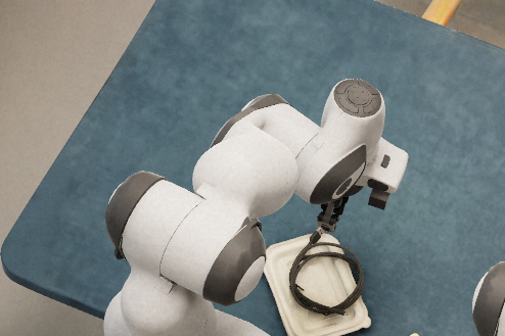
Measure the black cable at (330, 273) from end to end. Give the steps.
Real span: about 11.8 cm
Edge pixels: (306, 309), (348, 248)
Span in the image = sqrt((348 - 306)^2 + (309 - 248)^2) = 74 px
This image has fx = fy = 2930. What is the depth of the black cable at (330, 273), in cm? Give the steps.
Distance = focal length * real span / span in the image = 2930 * 11.8 / 74 = 467.2 cm
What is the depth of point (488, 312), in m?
3.676
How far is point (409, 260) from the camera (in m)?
4.518
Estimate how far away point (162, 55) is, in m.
4.714
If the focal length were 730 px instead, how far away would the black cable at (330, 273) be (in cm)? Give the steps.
Distance = focal length * real span / span in the image = 730 * 11.8 / 74 = 116.4 cm
